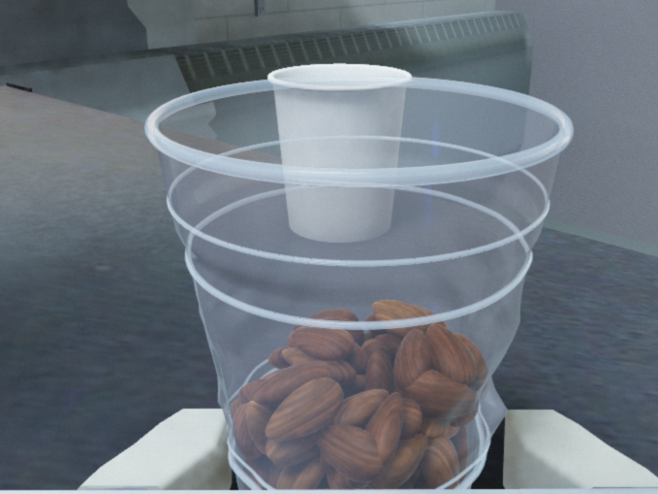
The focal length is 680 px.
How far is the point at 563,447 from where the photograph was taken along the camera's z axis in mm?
171

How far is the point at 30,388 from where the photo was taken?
0.867ft

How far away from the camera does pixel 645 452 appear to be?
227 millimetres

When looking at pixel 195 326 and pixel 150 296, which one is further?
pixel 150 296

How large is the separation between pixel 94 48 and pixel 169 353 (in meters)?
1.196

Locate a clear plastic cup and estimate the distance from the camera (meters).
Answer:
[323, 279], 0.123 meters

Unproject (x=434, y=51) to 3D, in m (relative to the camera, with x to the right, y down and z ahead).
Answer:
(0.311, -0.573, 1.977)

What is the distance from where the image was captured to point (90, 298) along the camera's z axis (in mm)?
333

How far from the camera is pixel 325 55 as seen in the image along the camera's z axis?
1.649m

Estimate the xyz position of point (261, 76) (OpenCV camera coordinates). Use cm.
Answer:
(-15.0, -37.6, 149.0)

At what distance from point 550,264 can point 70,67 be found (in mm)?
1058

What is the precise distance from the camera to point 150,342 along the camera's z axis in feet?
0.968

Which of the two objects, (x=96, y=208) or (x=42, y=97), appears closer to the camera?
(x=96, y=208)

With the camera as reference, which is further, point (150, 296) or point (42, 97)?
point (42, 97)

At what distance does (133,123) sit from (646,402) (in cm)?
56.4

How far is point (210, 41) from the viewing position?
153.8 cm

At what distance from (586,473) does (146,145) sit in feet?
1.701

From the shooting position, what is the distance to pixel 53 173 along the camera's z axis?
0.527 m
